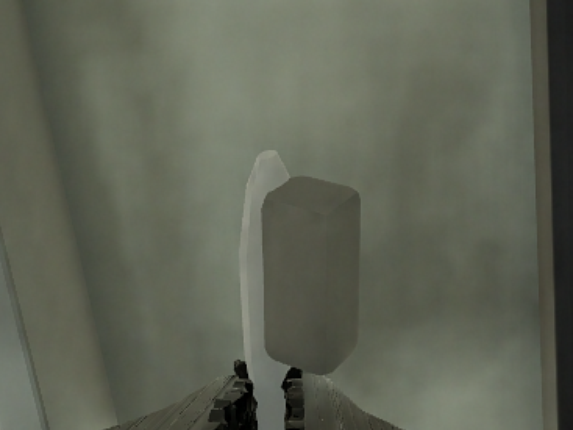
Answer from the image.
ok so point 99,93 and point 294,208, which one is further away from the camera in this shot
A. point 99,93
B. point 294,208
A

ok so point 427,315 and point 289,186, which one is further away from the camera in this shot
A. point 427,315
B. point 289,186
A

camera to point 525,5 distance pls
A. 16.0 cm
B. 29.3 cm
C. 53.9 cm
A

